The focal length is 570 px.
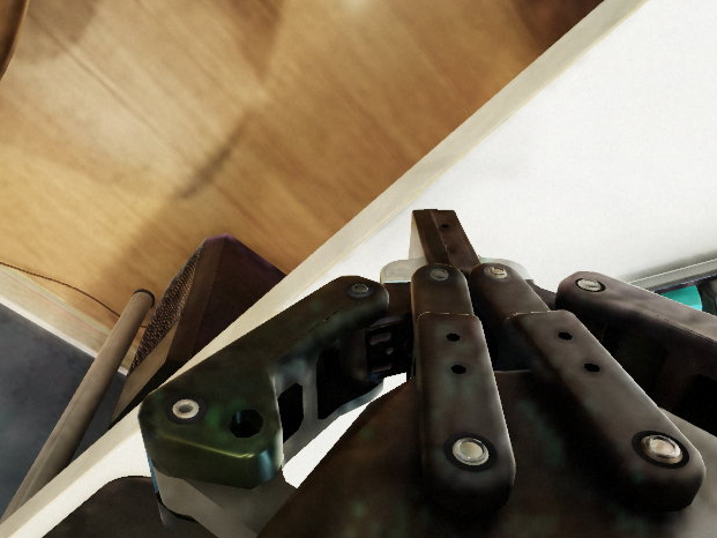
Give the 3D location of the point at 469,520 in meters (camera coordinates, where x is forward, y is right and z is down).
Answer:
(0.074, 0.014, 0.033)

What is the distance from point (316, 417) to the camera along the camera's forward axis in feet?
0.381

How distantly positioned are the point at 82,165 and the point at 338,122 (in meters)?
0.455

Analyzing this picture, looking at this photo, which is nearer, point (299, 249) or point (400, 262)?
point (400, 262)

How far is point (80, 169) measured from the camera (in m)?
1.002

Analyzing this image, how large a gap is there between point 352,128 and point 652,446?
955 mm

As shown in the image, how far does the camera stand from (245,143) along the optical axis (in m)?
0.998

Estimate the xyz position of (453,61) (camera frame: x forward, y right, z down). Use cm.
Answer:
(95.8, 14.7, -32.6)

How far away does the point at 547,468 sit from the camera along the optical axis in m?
0.083

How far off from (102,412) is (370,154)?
67.0 cm

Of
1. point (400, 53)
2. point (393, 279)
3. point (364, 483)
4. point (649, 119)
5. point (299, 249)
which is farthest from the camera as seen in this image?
point (299, 249)

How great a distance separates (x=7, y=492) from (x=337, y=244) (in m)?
0.772

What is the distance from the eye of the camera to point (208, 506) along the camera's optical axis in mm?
85

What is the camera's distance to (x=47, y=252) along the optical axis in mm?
1069

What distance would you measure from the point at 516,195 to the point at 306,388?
0.634 feet

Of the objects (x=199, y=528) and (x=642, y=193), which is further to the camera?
(x=642, y=193)

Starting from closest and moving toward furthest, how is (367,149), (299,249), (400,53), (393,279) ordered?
(393,279) → (400,53) → (367,149) → (299,249)

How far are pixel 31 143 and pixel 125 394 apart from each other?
0.493m

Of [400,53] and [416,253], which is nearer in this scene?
[416,253]

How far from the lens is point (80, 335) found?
42.12 inches

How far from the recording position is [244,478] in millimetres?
84

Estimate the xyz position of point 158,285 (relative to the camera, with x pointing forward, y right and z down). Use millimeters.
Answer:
(1111, -396, 34)

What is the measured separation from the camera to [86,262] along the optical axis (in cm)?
108.2
